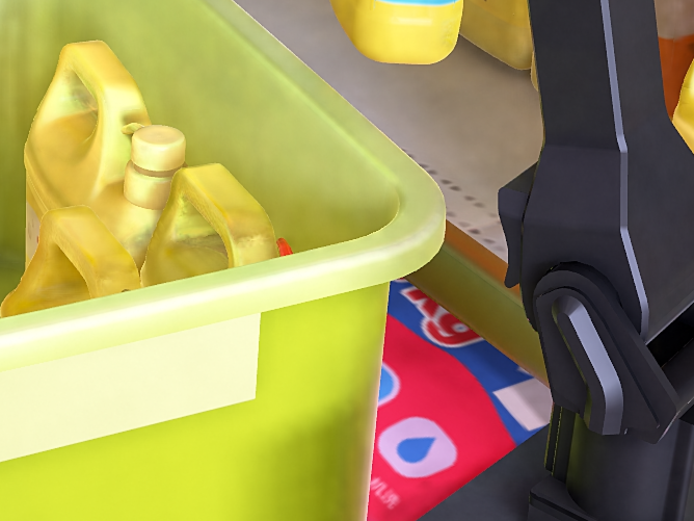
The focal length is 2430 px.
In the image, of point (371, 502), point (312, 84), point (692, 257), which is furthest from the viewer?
point (371, 502)

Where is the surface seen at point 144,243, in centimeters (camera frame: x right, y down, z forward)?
(-10.5, -0.9, 125.9)

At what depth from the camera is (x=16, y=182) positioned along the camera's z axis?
5.057 feet

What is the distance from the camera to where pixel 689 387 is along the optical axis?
0.934 metres

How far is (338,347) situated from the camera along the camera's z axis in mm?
1121

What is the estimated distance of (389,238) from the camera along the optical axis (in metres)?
1.093

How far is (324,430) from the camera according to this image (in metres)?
1.142

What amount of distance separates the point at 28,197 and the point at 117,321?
358 mm

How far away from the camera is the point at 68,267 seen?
1198 millimetres

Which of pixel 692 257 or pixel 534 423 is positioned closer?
pixel 692 257

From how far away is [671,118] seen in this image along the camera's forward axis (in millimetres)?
1594

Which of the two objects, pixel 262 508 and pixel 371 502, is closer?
pixel 262 508

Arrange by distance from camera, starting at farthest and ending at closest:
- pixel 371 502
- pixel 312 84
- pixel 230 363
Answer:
pixel 371 502 > pixel 312 84 > pixel 230 363

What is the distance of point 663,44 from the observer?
61.73 inches

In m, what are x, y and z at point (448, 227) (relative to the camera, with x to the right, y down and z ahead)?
(0.063, -0.021, 1.507)

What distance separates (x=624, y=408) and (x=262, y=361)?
0.724 feet

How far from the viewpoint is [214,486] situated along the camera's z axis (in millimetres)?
1124

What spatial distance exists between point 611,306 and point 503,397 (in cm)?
83.7

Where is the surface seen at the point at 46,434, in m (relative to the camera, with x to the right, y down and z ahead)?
(-0.128, 0.074, 1.034)

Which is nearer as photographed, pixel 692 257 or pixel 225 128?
pixel 692 257

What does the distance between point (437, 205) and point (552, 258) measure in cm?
19.1

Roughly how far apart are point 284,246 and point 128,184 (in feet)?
0.406

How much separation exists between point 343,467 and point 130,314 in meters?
0.180
